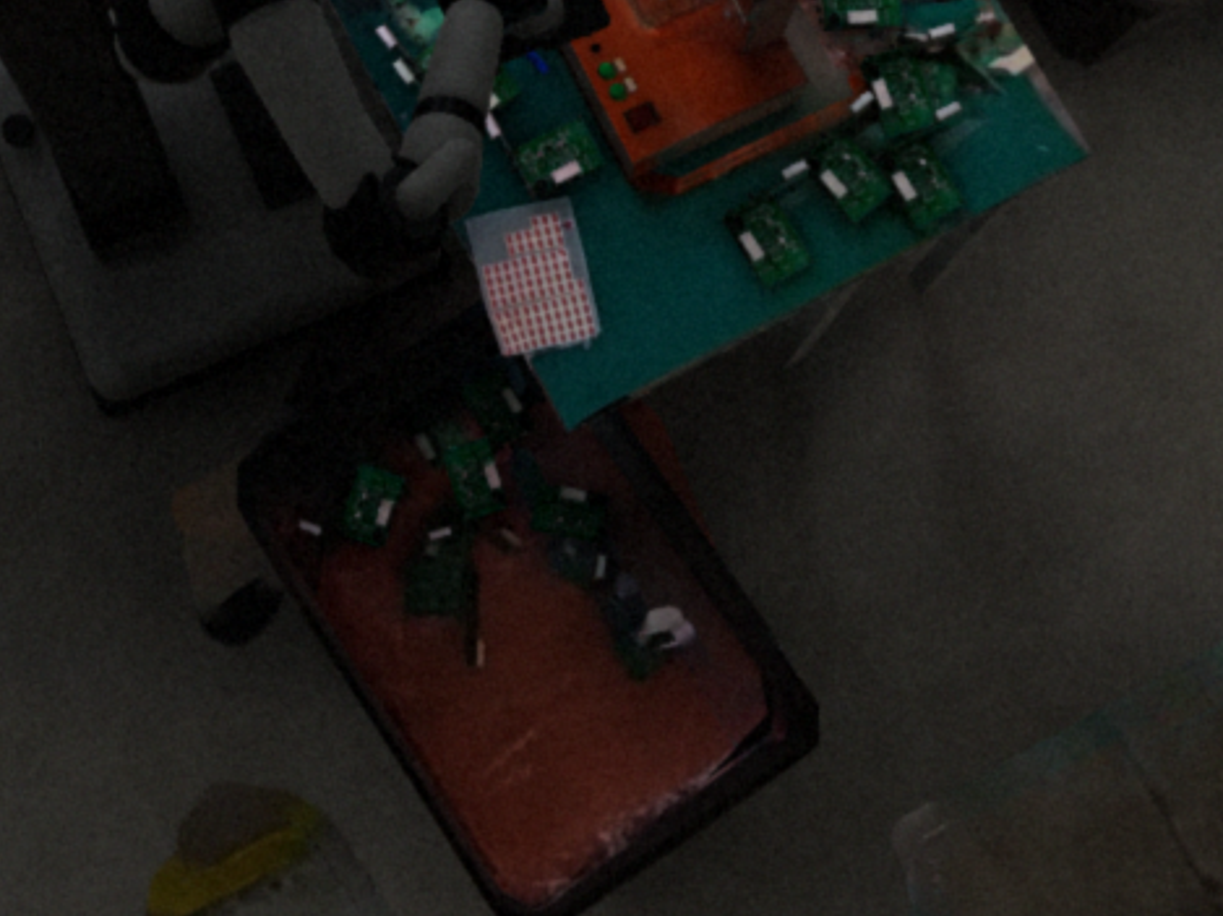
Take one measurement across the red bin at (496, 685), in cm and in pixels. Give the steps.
Real span ~ 62.6 cm
Opposite edges: (383, 363), (688, 840)
Span in pixels = sqrt((688 - 383)**2 + (840 - 363)**2) = 566 px
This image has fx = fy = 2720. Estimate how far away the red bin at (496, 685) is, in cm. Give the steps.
Distance from the camera = focal length * real span / span in pixels = 2720 * 62.6 / 566 = 300.8 cm
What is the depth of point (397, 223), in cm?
218.3
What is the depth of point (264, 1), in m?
2.21
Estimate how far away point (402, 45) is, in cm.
283.0
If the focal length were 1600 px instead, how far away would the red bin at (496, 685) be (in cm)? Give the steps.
Distance from the camera = focal length * real span / span in pixels = 1600 * 62.6 / 566 = 177.0 cm
